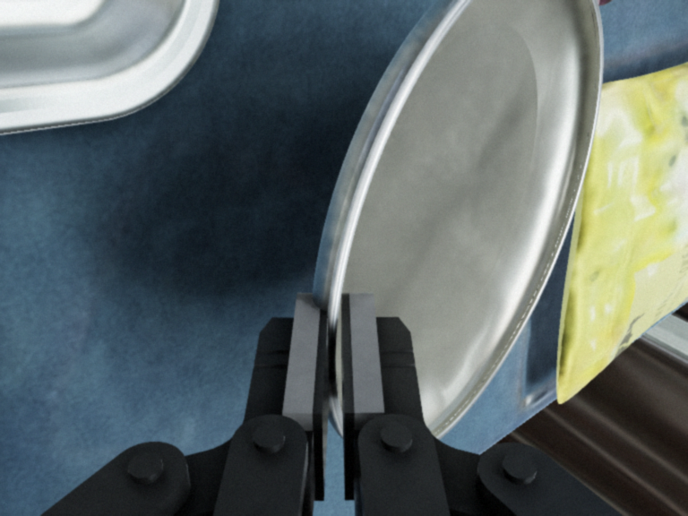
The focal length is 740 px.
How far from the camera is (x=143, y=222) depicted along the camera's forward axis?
21.8 centimetres

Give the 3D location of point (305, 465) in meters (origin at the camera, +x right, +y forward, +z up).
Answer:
(-0.006, 0.114, -0.032)

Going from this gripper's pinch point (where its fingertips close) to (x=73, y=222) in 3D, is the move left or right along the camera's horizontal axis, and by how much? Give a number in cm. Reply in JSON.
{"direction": "left", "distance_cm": 7.3}

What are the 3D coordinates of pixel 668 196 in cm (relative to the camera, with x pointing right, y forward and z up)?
(15.3, 34.7, 2.9)

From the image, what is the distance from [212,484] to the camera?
0.115 m

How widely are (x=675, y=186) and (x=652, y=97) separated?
0.047 meters

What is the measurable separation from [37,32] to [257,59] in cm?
6.6

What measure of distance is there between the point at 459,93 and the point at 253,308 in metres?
0.116

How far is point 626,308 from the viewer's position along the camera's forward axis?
15.01 inches

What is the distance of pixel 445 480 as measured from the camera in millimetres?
115

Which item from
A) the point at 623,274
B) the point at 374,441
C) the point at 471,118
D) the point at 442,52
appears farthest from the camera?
the point at 623,274

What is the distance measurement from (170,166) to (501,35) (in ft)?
0.328

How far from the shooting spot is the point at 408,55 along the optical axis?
0.139m

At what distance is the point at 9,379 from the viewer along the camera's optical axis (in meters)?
0.211

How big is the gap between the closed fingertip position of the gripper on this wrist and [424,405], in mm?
80

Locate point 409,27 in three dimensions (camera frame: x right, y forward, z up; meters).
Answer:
(0.023, 0.253, 0.079)

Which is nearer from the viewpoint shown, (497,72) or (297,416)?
(297,416)

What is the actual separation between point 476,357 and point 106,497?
0.158 meters

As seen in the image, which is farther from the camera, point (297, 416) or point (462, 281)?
point (462, 281)

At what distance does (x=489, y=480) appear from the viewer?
109 millimetres

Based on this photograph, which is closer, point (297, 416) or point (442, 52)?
point (297, 416)

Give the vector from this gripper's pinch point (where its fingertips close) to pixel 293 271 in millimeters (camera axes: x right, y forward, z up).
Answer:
(-17, 113, 14)

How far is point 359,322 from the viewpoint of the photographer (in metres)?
0.142

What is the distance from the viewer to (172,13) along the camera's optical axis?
17.9 cm

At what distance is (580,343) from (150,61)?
28.0 cm

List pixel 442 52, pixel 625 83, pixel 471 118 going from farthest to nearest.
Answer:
pixel 625 83
pixel 471 118
pixel 442 52

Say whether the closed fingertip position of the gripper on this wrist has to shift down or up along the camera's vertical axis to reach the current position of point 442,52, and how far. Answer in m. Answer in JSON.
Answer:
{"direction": "up", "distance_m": 0.065}
